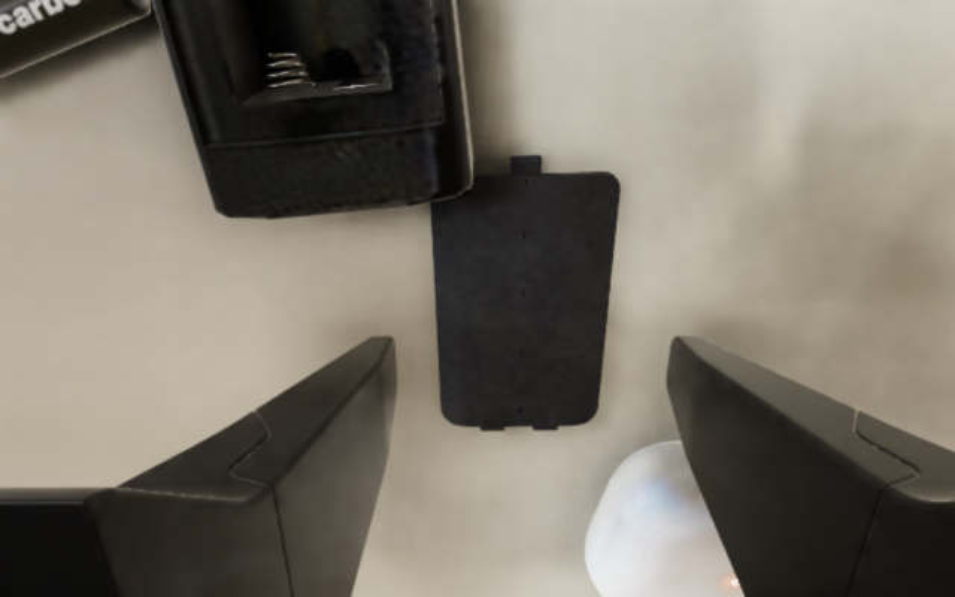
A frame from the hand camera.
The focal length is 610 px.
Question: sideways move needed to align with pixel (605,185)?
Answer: right by 1.3 centimetres

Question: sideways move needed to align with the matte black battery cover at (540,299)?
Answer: right by 0.3 centimetres

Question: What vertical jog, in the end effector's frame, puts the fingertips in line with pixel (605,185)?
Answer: up by 3.0 centimetres

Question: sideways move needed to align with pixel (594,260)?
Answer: right by 1.3 centimetres

